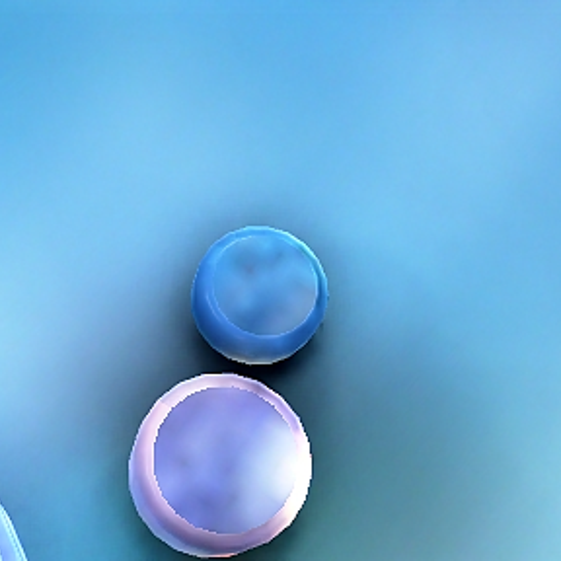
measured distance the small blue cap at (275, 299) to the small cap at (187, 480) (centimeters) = 4.0
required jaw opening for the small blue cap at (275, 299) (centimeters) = 2.6
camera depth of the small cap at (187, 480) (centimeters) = 18.0
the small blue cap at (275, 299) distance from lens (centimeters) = 20.1
